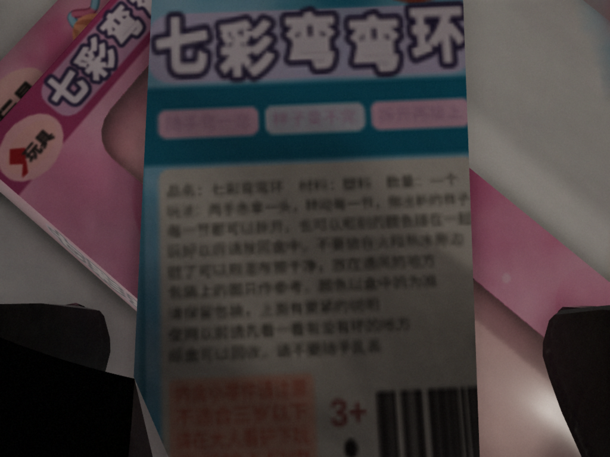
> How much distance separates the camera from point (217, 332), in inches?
4.8 inches
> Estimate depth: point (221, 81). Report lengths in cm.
13.0 centimetres
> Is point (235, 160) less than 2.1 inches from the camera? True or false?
False
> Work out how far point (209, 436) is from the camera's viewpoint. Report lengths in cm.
11.9 centimetres
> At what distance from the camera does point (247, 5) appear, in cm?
13.2 centimetres
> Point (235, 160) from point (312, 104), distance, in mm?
19 millimetres
